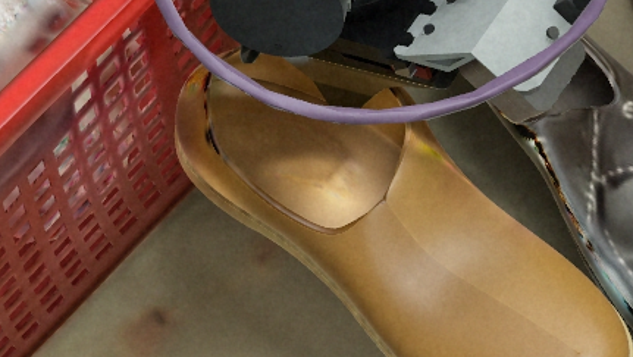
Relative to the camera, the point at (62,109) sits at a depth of 46.6 inches.
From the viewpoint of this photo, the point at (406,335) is 45.1 inches away.
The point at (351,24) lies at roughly 43.2 inches from the camera.
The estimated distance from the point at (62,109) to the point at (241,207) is 3.9 inches.
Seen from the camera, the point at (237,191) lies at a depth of 45.9 inches.
